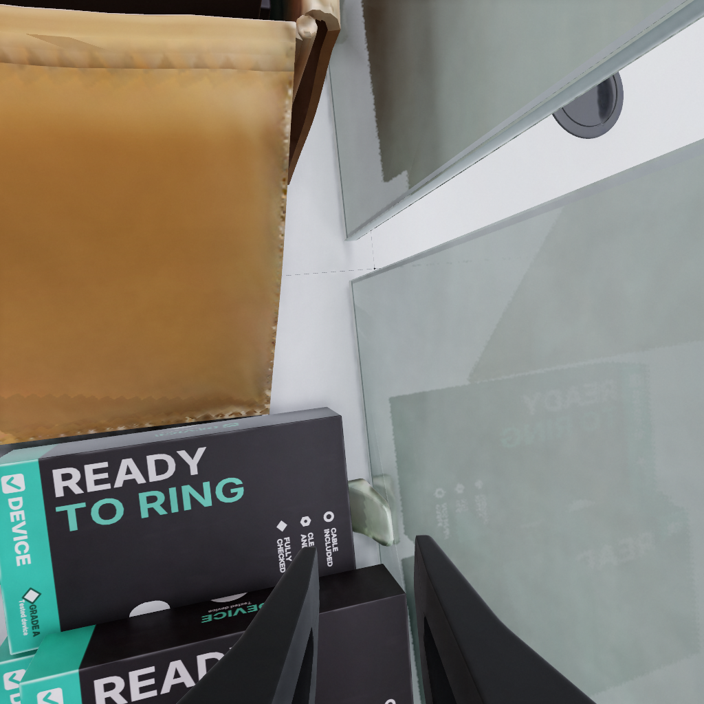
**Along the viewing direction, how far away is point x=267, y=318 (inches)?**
9.1 inches

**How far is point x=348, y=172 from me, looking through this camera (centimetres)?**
31.8 centimetres

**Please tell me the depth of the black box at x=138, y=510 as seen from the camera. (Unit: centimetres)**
28.4 centimetres

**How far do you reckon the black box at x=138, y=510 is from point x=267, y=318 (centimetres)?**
14.5 centimetres

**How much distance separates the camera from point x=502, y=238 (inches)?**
6.5 inches

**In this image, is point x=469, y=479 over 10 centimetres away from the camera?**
yep

